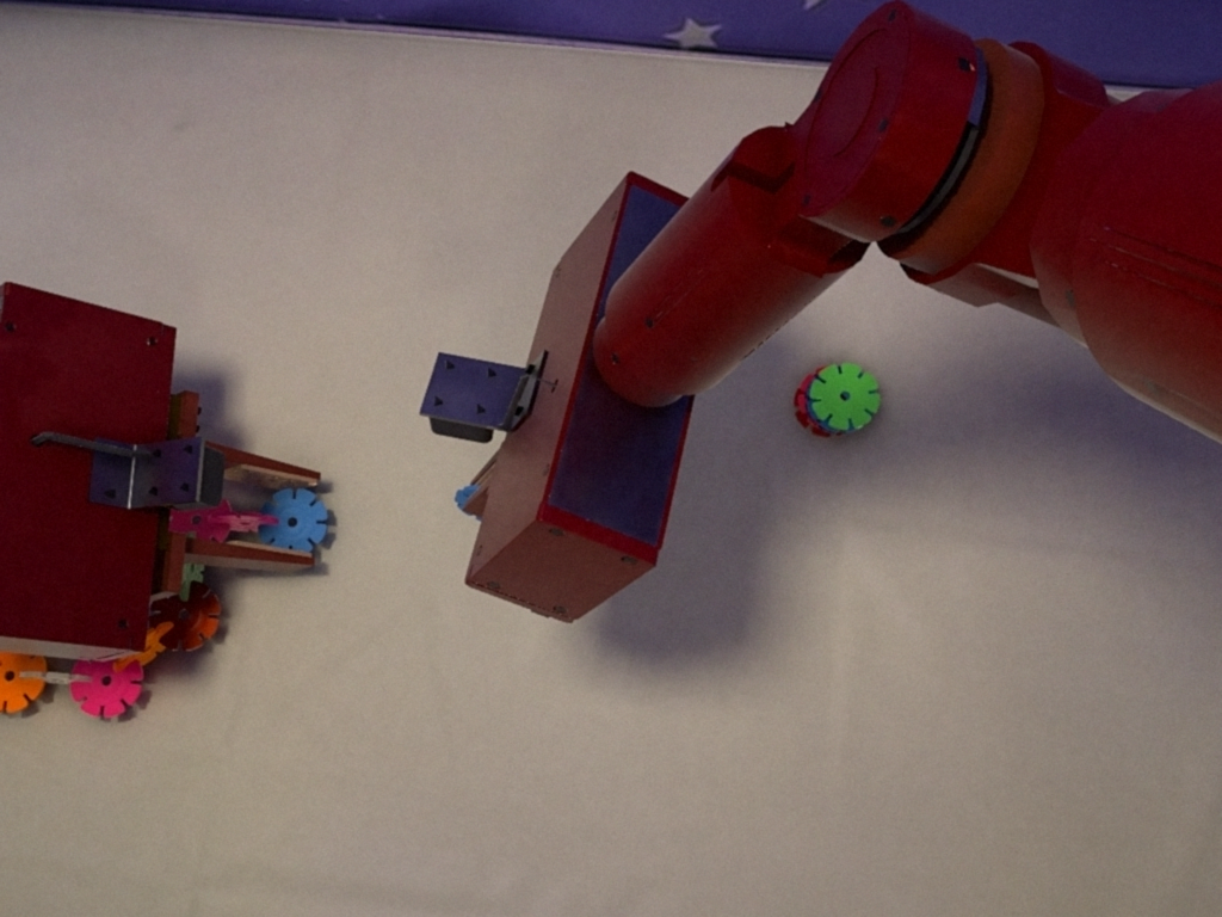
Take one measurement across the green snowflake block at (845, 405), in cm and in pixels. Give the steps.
True size: about 3.2 cm
Opposite edges: (841, 364), (848, 428)
Apparent size = sqrt((848 - 841)^2 + (428 - 364)^2) = 64 px
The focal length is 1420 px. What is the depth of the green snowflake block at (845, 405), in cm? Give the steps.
Depth = focal length * true size / apparent size = 1420 * 3.2 / 64 = 71.0 cm
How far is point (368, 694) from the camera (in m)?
0.656
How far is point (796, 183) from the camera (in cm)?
37.4
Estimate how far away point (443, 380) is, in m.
0.526
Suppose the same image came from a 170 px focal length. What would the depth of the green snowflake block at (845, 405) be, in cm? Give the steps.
Depth = focal length * true size / apparent size = 170 * 3.2 / 64 = 8.5 cm
